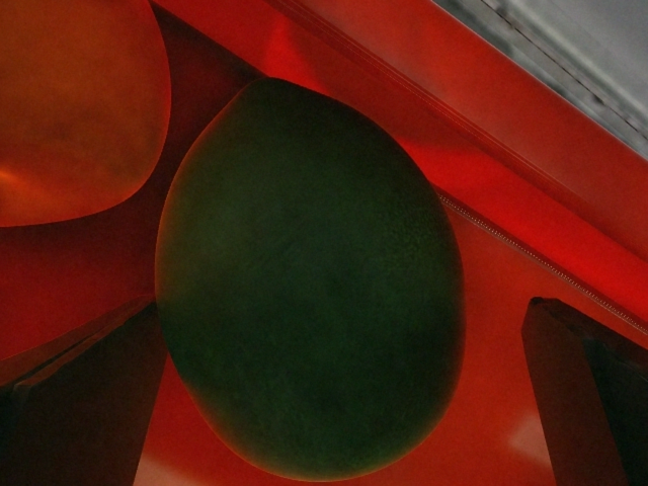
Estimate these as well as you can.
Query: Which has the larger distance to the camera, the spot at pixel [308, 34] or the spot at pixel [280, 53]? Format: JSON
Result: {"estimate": "spot at pixel [280, 53]"}
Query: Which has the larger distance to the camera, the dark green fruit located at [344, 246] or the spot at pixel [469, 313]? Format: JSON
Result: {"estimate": "spot at pixel [469, 313]"}
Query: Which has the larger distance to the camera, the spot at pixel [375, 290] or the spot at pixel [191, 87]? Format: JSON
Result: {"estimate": "spot at pixel [191, 87]"}
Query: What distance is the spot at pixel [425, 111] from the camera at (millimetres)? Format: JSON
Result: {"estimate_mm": 96}
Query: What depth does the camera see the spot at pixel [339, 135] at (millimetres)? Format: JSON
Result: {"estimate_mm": 115}
